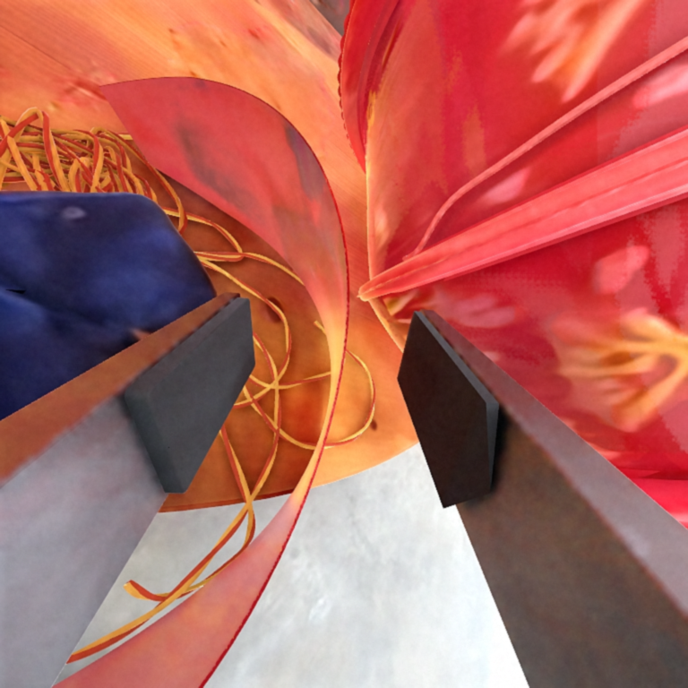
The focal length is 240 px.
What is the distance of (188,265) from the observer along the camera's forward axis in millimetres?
139

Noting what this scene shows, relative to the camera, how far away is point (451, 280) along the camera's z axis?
0.122 meters

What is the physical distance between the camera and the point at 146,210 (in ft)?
0.441

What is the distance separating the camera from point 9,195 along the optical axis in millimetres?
102

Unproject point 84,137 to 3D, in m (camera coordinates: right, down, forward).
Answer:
(-0.177, -0.141, 0.164)

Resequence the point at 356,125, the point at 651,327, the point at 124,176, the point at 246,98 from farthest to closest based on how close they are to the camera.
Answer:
1. the point at 356,125
2. the point at 124,176
3. the point at 246,98
4. the point at 651,327

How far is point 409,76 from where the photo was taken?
0.129m

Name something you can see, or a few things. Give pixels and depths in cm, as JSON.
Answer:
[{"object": "tangled red yellow string", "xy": [32, 147], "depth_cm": 14.3}, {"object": "thin curved red strip", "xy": [259, 160], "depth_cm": 14.8}]

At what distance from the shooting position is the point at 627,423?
0.108 m

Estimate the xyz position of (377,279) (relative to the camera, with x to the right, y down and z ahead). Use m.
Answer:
(0.020, -0.039, 0.145)

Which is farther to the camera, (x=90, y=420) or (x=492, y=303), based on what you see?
(x=492, y=303)

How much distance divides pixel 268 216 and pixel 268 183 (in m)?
0.036

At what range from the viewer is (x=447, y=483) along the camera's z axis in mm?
44

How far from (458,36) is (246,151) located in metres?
0.120

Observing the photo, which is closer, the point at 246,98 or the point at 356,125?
the point at 246,98

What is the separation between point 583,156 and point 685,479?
0.496 ft

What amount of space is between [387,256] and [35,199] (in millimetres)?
171

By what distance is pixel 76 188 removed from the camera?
0.144m
